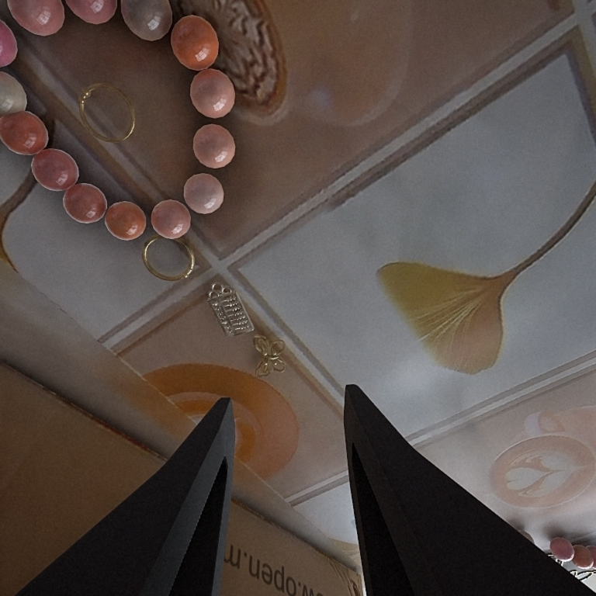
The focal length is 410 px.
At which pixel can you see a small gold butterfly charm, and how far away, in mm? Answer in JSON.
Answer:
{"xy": [265, 356], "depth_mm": 131}

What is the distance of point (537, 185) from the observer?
106 millimetres

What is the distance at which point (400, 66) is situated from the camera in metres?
0.092

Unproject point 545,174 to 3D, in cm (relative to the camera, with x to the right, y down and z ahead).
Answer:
(6.4, -3.2, 10.5)

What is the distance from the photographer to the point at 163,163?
0.337 feet

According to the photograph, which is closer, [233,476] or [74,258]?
[74,258]

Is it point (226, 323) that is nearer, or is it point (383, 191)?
point (383, 191)

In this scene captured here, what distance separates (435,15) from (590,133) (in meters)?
0.049

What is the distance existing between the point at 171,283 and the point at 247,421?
6.1 cm

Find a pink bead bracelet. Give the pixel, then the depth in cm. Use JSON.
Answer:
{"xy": [26, 125], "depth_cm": 8.9}

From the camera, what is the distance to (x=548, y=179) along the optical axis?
0.105 m

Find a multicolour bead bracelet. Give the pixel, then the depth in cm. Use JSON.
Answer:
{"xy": [587, 559], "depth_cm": 18.1}

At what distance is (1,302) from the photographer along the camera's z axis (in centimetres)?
12.2

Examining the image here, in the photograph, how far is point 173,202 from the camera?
101 mm

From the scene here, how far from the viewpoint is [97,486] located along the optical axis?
0.129 m

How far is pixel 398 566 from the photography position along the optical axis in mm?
85

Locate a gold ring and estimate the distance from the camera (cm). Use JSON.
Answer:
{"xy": [191, 264], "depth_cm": 11.4}

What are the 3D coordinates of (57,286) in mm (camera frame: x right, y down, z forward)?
(-71, -3, 120)

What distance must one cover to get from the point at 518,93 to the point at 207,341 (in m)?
0.108

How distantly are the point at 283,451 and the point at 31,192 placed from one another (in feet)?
0.395

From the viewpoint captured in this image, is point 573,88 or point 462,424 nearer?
point 573,88
